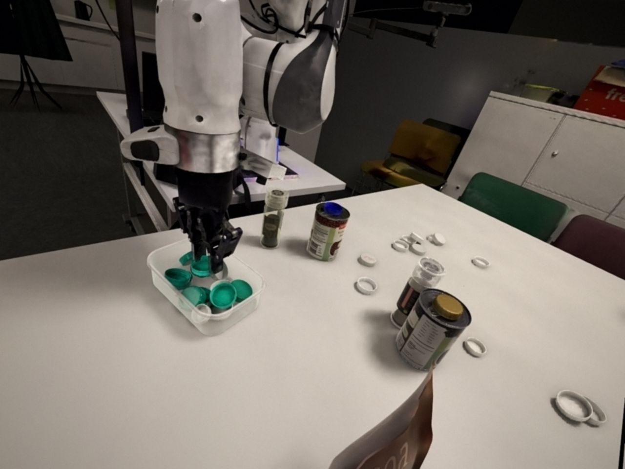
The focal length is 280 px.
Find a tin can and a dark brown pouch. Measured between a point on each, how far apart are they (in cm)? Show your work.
Tin can: pixel (328, 228), depth ~ 57.1 cm
Dark brown pouch: pixel (384, 440), depth ~ 15.1 cm
Gap across the image ~ 12.5 cm
Depth gap = 57.1 - 15.1 = 42.0 cm
Total distance = sqrt(gap across the image**2 + depth gap**2) = sqrt(12.5**2 + 42.0**2) = 43.8 cm
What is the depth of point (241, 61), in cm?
30.3
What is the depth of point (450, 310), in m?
0.382
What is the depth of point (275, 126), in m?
0.389
